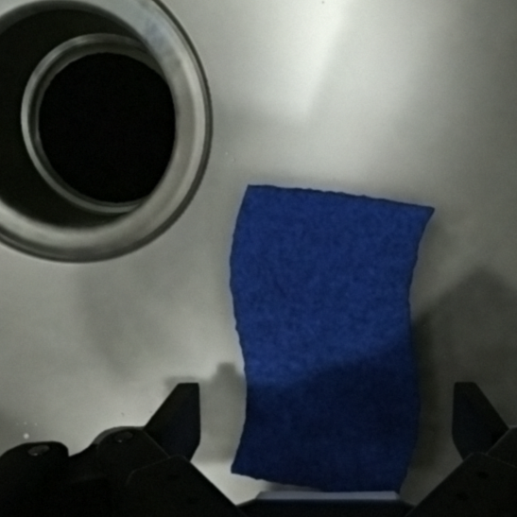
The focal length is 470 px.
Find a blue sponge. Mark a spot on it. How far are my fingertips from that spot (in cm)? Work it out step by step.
Where the fingertips would meet: pixel (327, 393), depth ≈ 17.4 cm
Blue sponge: pixel (300, 334), depth ≈ 17.5 cm
Forward = object depth − fingertip depth = 17.5 − 17.4 = 0.1 cm
Right of the fingertips ≈ -1.0 cm
Down from the fingertips ≈ -2.2 cm
Straight-line distance = √(forward² + right² + down²) = √(0.1² + (-1.0)² + (-2.2)²) = 2.4 cm
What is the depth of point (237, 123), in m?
0.188
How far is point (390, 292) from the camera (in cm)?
17.3
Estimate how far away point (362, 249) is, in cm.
17.2
